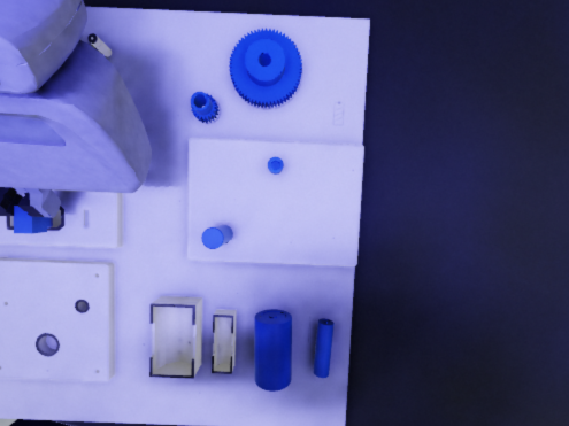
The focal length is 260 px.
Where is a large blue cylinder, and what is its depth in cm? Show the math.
Position in the image: (267, 349)
Endpoints: (254, 350), (291, 350)
Size in the image = 291 - 254 = 37 px
Physical size: about 3.2 cm
Depth = focal length * physical size / size in the image = 260 * 3.2 / 37 = 22.5 cm
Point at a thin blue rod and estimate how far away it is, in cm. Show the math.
Position in the image: (320, 353)
Endpoints: (320, 377), (326, 319)
Size in the image = sqrt((326 - 320)^2 + (377 - 319)^2) = 58 px
Physical size: about 5.2 cm
Depth = focal length * physical size / size in the image = 260 * 5.2 / 58 = 23.3 cm
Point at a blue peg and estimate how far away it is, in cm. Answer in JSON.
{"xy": [218, 232], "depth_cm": 18.8}
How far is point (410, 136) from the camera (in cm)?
23.8
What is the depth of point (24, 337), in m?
0.23
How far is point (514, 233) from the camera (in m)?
0.24
